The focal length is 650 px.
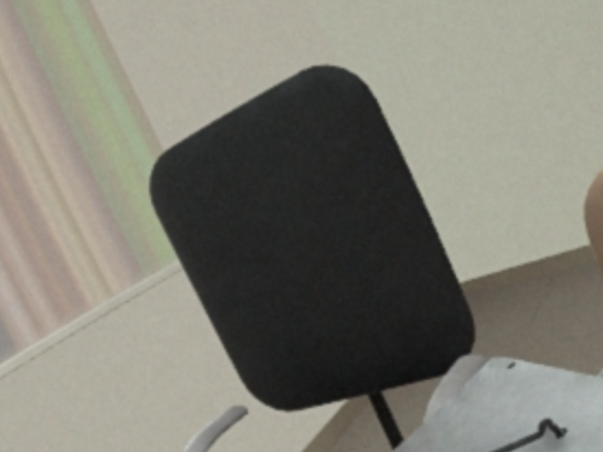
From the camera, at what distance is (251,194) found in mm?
1064

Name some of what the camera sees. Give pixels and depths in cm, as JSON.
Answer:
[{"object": "black chair", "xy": [299, 273], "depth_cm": 106.3}]

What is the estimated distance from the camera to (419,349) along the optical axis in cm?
101.7

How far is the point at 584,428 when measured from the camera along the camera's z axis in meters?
0.204

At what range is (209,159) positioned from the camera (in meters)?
1.090

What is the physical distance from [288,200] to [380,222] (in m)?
0.152

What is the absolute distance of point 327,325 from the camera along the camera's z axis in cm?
107.0

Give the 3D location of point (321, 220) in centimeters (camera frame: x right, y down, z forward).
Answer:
(3.1, -0.9, 102.0)

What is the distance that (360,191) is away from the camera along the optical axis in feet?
3.229

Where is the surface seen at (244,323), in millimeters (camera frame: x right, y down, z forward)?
(-101, 173, 1148)

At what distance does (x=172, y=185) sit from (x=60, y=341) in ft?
2.642

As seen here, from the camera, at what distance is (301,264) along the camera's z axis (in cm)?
105.6

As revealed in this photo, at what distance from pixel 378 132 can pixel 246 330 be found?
1.414 ft

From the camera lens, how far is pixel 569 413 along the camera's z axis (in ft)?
0.715
